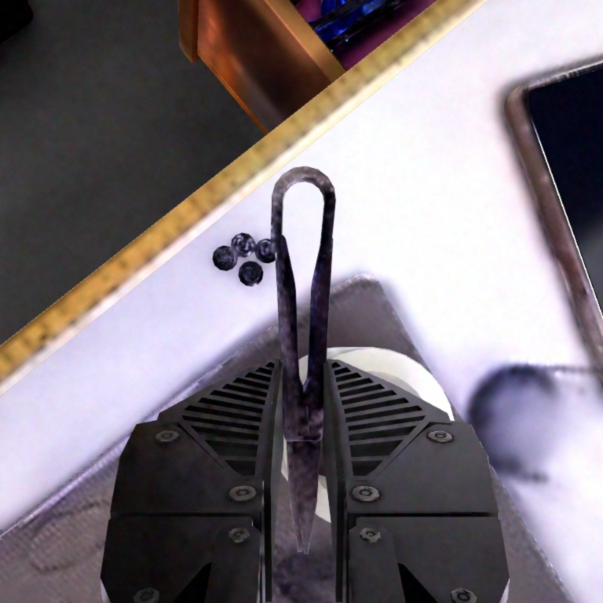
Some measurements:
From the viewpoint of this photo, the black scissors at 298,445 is 16.7 cm away.
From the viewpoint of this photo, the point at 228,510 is 9.5 cm away.
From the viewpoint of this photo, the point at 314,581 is 24.9 cm away.
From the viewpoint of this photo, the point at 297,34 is 32.4 cm away.
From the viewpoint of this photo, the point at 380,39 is 37.7 cm away.
